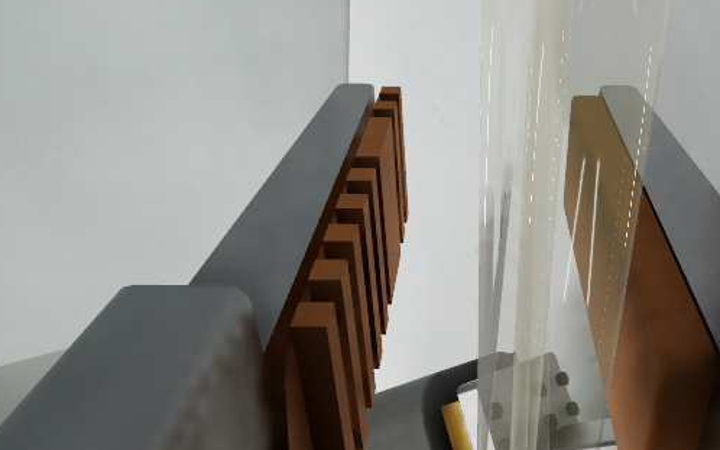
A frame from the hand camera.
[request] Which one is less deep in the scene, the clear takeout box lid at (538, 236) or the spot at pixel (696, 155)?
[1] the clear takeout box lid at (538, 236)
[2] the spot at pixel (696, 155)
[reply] 1
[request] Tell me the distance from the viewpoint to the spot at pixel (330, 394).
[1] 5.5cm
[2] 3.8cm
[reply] 2
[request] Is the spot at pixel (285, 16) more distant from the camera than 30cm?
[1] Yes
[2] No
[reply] 1
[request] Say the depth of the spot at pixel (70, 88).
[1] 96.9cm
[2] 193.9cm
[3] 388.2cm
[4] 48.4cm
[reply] 4
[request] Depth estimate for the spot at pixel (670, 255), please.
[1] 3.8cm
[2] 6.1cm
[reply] 1
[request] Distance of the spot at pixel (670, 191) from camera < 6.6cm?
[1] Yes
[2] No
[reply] 1
